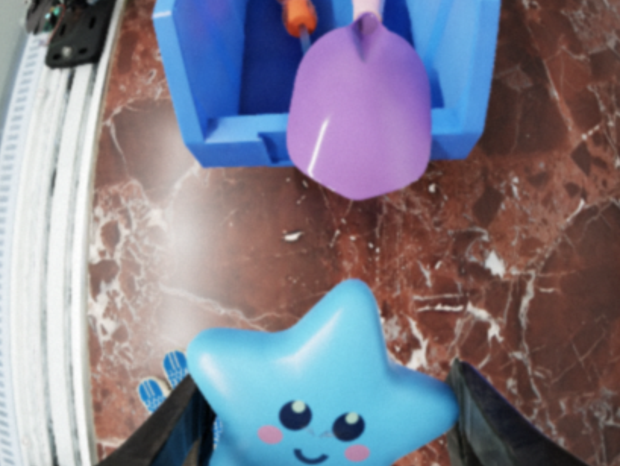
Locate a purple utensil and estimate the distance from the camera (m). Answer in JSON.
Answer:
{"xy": [341, 88], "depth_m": 0.174}

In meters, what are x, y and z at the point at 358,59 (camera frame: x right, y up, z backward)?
(0.023, 0.082, -0.177)

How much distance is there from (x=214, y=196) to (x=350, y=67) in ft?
0.558

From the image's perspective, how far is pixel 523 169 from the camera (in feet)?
0.963

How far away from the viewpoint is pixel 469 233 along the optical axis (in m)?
0.291

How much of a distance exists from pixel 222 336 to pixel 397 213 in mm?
230

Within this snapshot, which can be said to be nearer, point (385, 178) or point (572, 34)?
point (385, 178)

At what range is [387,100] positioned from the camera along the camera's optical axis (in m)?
0.173

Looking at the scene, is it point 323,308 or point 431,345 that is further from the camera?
point 431,345

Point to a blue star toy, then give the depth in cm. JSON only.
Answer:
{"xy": [314, 422], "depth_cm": 7.9}

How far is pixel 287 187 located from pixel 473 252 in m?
0.152

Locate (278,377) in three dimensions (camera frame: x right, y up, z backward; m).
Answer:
(-0.006, -0.030, -0.079)

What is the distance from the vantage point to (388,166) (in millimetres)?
171

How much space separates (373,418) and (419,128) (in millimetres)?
138

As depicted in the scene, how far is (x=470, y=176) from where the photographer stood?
296 millimetres

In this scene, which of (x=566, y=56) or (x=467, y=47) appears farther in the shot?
(x=566, y=56)

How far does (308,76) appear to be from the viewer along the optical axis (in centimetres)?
18.5

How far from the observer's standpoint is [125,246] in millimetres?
308

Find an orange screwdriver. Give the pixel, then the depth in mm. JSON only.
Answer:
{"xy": [303, 22], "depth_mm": 221}

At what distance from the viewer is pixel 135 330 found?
0.299m
